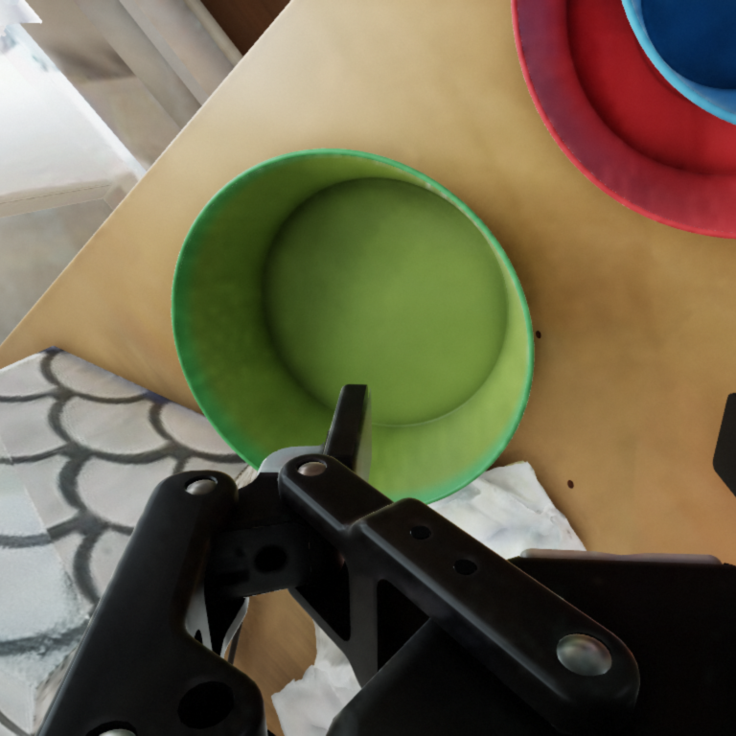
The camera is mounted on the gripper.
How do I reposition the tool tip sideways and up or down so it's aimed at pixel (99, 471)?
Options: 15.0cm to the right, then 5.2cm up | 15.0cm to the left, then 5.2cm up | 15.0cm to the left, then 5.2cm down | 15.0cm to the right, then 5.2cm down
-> 15.0cm to the left, then 5.2cm down
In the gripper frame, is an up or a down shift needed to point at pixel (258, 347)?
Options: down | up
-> down
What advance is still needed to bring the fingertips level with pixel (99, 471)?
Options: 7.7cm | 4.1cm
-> 4.1cm
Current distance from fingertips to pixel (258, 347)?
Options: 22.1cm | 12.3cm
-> 12.3cm
